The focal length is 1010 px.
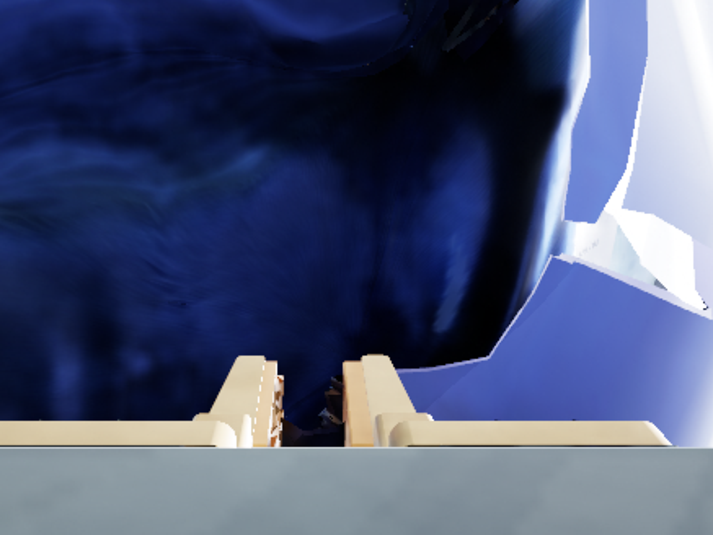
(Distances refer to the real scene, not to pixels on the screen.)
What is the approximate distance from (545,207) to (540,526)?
32.5cm

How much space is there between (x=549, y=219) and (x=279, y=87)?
140 millimetres

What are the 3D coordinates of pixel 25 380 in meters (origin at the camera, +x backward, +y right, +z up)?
(-0.242, -0.080, -0.027)

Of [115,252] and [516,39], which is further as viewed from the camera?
[516,39]

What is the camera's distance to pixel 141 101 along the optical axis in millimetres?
268

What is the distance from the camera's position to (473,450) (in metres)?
0.086

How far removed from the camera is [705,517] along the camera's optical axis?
0.075 metres

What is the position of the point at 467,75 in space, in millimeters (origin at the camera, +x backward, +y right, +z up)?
(-349, 38, 66)

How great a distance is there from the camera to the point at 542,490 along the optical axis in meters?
0.079

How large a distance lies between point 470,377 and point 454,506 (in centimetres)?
10.2

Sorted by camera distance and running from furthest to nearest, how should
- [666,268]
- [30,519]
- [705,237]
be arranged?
[666,268] > [705,237] > [30,519]

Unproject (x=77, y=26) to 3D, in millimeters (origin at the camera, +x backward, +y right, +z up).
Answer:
(-264, -74, 64)

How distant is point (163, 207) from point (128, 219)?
0.011 m

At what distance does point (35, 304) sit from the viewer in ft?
0.789

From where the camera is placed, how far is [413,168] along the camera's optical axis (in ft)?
1.118

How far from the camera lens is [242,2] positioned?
11.96 inches

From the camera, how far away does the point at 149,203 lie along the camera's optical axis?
0.847 feet

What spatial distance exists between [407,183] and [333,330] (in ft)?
0.186

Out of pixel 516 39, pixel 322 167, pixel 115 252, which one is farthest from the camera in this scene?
pixel 516 39

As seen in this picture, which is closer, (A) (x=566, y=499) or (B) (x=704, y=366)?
(A) (x=566, y=499)

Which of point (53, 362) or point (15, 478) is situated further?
point (53, 362)

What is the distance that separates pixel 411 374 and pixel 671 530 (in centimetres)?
9.6

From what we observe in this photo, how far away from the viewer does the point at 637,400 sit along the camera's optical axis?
0.664 ft
